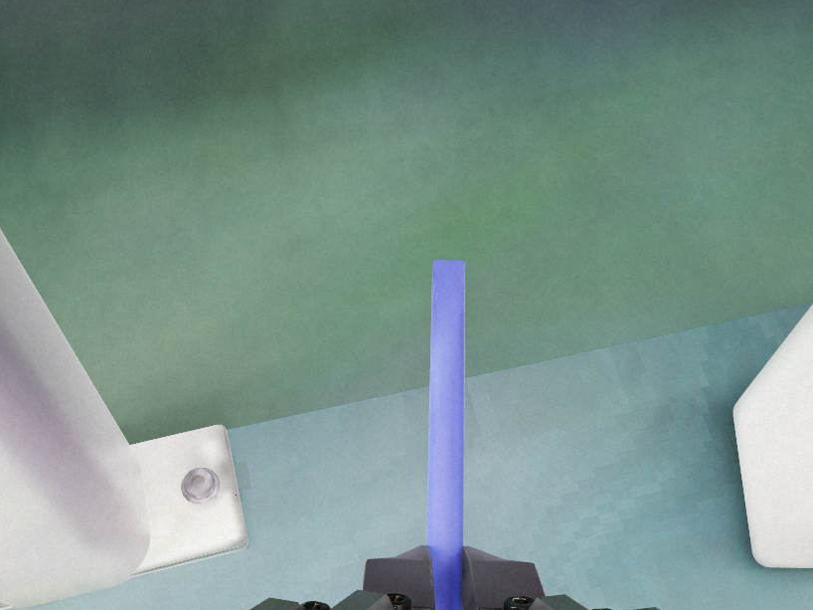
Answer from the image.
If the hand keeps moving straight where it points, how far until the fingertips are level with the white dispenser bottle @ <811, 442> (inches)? 1.5 in
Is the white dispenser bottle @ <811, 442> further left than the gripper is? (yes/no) no
